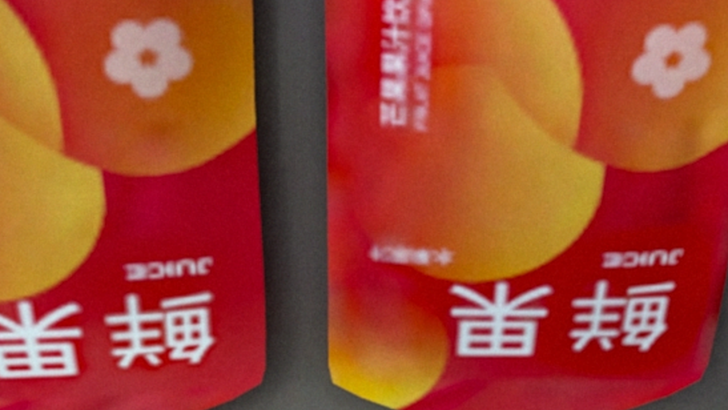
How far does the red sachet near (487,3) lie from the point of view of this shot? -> 149 mm
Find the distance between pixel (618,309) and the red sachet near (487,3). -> 61 mm
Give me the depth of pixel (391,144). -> 164 mm
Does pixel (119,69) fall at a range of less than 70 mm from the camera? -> nope
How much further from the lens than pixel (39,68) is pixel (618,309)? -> 26 mm
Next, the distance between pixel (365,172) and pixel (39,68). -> 51 mm
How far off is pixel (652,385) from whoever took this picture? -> 188 mm
